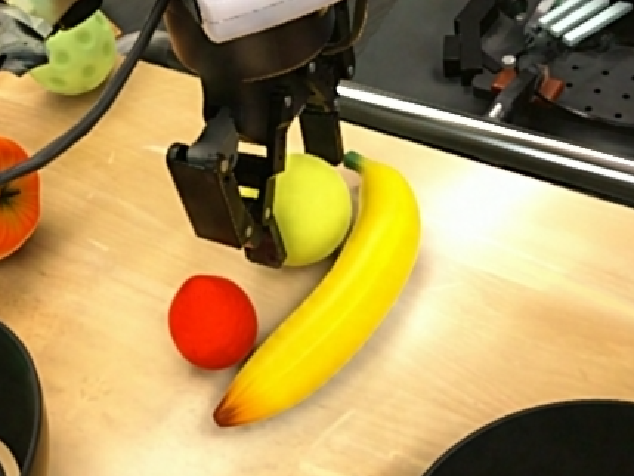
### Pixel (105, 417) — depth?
~47.4 centimeters

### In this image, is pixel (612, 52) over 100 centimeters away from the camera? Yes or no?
No

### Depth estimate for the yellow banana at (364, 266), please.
~47.0 centimeters

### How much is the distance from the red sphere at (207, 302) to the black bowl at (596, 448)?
~18.8 centimeters

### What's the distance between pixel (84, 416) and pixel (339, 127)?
~20.0 centimeters

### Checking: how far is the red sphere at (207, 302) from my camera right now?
~45.5 centimeters

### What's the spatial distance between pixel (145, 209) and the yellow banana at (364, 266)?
~16.7 centimeters

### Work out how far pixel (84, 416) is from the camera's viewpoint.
~47.7 centimeters

